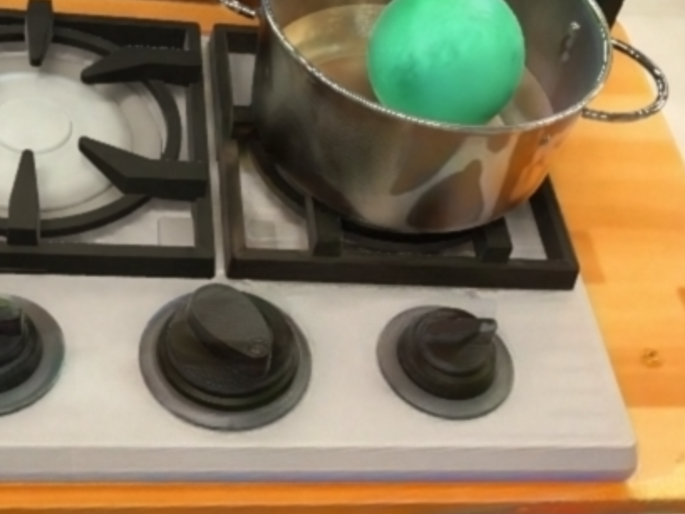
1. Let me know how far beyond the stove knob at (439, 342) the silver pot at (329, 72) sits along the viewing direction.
7.7 centimetres
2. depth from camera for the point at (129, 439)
34.2 centimetres
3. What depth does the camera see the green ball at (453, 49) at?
39.2 centimetres
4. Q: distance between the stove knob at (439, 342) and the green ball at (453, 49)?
10.6 centimetres
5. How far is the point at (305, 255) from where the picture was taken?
39.5 centimetres
